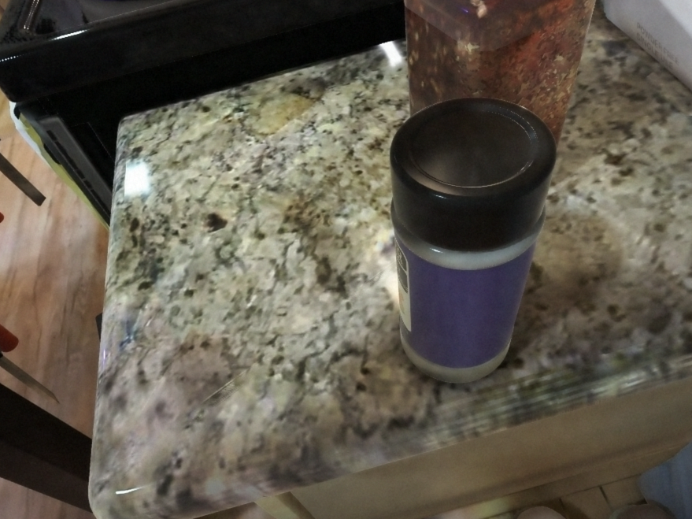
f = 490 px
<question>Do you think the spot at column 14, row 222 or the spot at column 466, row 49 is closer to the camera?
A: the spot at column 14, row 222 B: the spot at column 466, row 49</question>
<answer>B: the spot at column 466, row 49</answer>
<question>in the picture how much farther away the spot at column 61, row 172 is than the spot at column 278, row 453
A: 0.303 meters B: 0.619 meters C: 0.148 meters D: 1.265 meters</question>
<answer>A: 0.303 meters</answer>
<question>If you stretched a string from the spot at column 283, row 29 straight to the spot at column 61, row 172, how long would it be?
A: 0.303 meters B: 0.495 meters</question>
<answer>A: 0.303 meters</answer>
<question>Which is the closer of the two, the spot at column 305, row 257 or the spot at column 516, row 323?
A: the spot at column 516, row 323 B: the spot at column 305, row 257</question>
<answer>A: the spot at column 516, row 323</answer>
